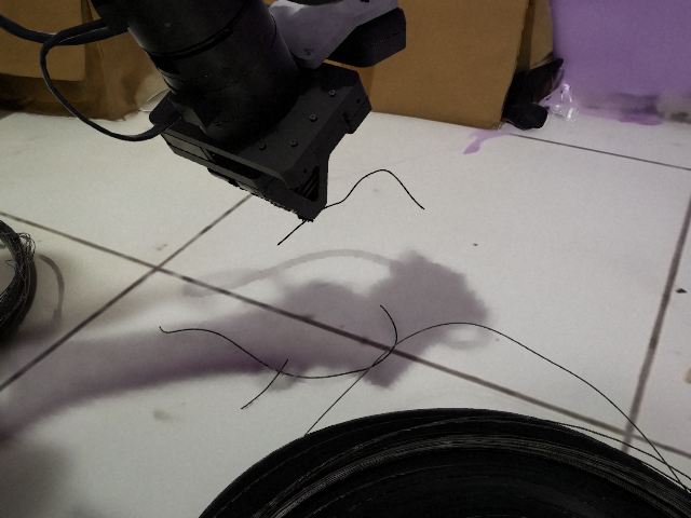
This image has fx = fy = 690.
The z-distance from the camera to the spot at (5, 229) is 64.2 centimeters.
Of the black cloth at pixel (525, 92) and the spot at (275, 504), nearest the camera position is the spot at (275, 504).
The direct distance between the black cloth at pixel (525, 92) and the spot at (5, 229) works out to 61.6 centimeters.
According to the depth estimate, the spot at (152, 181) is 75.3 centimeters from the camera.
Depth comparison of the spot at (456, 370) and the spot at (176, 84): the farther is the spot at (456, 370).
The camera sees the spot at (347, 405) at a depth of 48.2 centimeters.
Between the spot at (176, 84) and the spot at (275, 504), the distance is 19.9 centimeters.
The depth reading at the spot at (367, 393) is 49.1 centimeters.
